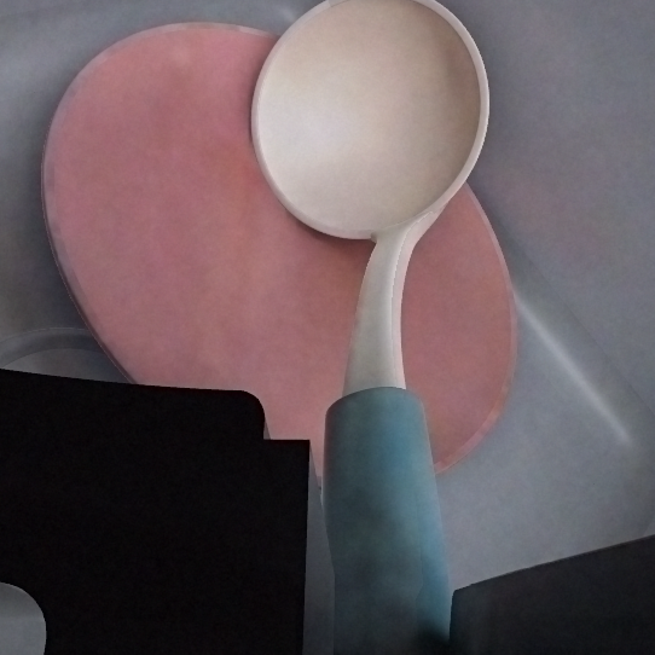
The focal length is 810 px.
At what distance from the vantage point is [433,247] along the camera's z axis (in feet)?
0.573

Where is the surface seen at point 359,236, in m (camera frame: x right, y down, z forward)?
(0.006, -0.017, 0.154)

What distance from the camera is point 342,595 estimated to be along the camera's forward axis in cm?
8.4

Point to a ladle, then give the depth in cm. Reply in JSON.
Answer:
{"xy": [380, 92], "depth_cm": 16.5}

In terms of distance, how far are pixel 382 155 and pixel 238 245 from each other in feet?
0.122

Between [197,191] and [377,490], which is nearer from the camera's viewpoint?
[377,490]

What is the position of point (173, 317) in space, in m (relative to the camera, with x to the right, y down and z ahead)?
(-0.025, -0.002, 0.132)

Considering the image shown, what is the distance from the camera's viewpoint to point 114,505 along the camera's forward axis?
0.099ft

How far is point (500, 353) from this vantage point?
0.538 feet

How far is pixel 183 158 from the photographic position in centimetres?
15.1

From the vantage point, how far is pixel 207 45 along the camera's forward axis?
16.0 cm

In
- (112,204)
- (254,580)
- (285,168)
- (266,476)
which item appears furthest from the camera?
(285,168)

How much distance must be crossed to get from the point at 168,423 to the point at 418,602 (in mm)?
68

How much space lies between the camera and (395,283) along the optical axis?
0.399 feet

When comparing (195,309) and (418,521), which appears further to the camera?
(195,309)

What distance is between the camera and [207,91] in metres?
0.159

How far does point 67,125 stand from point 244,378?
0.051m

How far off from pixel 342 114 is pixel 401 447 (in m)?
0.093
